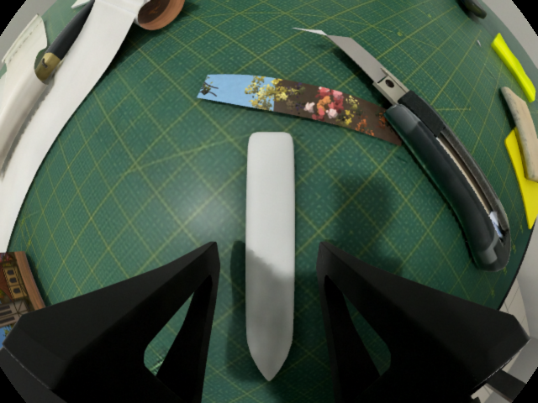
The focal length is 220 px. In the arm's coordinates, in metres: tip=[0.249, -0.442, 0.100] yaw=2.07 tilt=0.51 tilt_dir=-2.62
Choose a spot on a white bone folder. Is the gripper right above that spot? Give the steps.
White bone folder: at (273, 156)
Spot straight below the gripper: (268, 251)
Gap right in the picture ≈ 0.003 m
Gap up in the picture ≈ 0.046 m
Picture right, in the arm's axes = (cos(yaw), sin(yaw)) = (cos(2.07), sin(2.07)) = (-0.479, 0.878)
Picture up, in the arm's axes = (-sin(yaw), cos(yaw)) = (-0.878, -0.479)
Move = gap right × picture right + gap up × picture up = 0.003 × (-0.479, 0.878) + 0.046 × (-0.878, -0.479) = (-0.042, -0.019) m
Goal = tip + move = (0.249, -0.442) + (-0.042, -0.019) = (0.207, -0.461) m
Length of the move = √((-0.042)² + (-0.019)²) = 0.046 m
Lined up (within 0.02 m)? 0.046 ≥ 0.02, so no
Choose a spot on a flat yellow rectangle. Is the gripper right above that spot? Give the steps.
Flat yellow rectangle: at (509, 149)
Spot straight below the gripper: (268, 251)
Gap right in the picture ≈ 0.226 m
Gap up in the picture ≈ 0.074 m
Picture right, in the arm's axes = (cos(yaw), sin(yaw)) = (cos(2.07), sin(2.07)) = (-0.479, 0.878)
Picture up, in the arm's axes = (-sin(yaw), cos(yaw)) = (-0.878, -0.479)
Move = gap right × picture right + gap up × picture up = 0.226 × (-0.479, 0.878) + 0.074 × (-0.878, -0.479) = (-0.173, 0.163) m
Goal = tip + move = (0.249, -0.442) + (-0.173, 0.163) = (0.076, -0.279) m
Length of the move = √((-0.173)² + 0.163²) = 0.238 m
Lined up (within 0.02 m)? 0.238 ≥ 0.02, so no
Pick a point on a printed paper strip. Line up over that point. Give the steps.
Printed paper strip: at (335, 112)
Spot straight below the gripper: (268, 251)
Gap right in the picture ≈ 0.038 m
Gap up in the picture ≈ 0.075 m
Picture right, in the arm's axes = (cos(yaw), sin(yaw)) = (cos(2.07), sin(2.07)) = (-0.479, 0.878)
Picture up, in the arm's axes = (-sin(yaw), cos(yaw)) = (-0.878, -0.479)
Move = gap right × picture right + gap up × picture up = 0.038 × (-0.479, 0.878) + 0.075 × (-0.878, -0.479) = (-0.084, -0.003) m
Goal = tip + move = (0.249, -0.442) + (-0.084, -0.003) = (0.165, -0.445) m
Length of the move = √((-0.084)² + (-0.003)²) = 0.084 m
Lined up before moving (within 0.02 m)? 0.084 ≥ 0.02, so no
